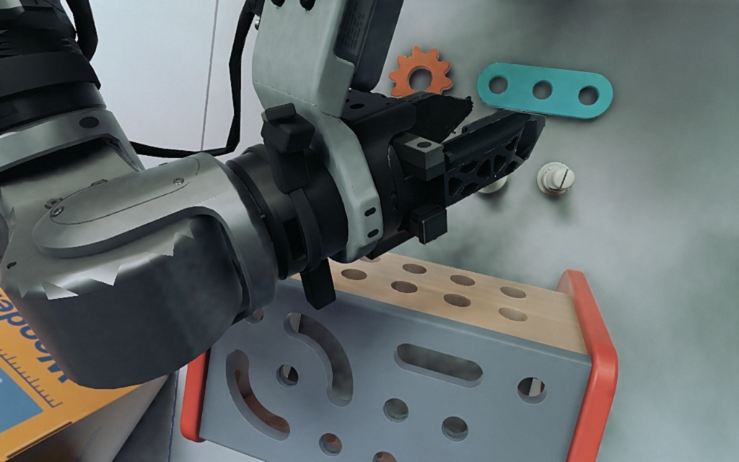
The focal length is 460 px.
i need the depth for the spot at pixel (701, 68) ~34.9cm.
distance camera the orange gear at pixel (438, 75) ~39.0cm.
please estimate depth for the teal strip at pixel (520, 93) ~37.7cm.
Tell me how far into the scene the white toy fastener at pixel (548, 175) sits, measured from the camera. ~35.4cm.
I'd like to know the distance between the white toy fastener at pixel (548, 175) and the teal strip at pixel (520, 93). ~7.5cm.
